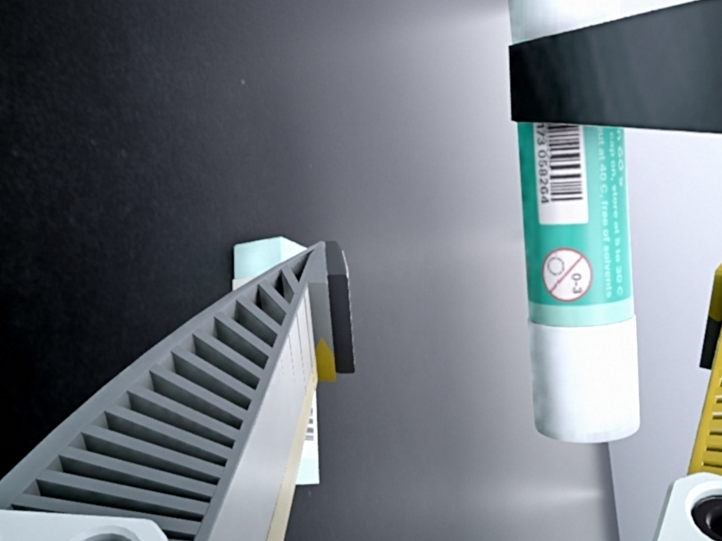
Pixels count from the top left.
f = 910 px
* **closer_to_gripper point (435, 166) vs point (362, 309):** point (362, 309)
* **point (503, 169) L-R distance from jaws:** 1.4 inches right
* **approach-axis distance from the jaw tips to point (503, 169):** 13.8 inches
